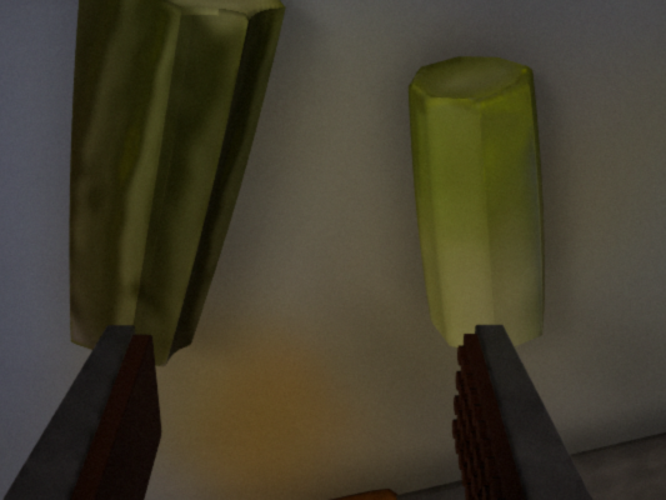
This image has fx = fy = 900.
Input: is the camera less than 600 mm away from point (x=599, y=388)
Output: Yep.
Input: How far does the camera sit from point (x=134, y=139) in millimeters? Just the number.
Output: 178
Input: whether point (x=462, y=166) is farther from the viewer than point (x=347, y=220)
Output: Nope.
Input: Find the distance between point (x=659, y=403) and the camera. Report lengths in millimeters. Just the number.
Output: 253
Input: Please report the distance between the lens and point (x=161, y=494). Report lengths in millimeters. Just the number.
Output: 273
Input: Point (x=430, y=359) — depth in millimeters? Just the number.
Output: 245
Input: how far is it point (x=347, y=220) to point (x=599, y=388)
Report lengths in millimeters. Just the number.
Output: 89
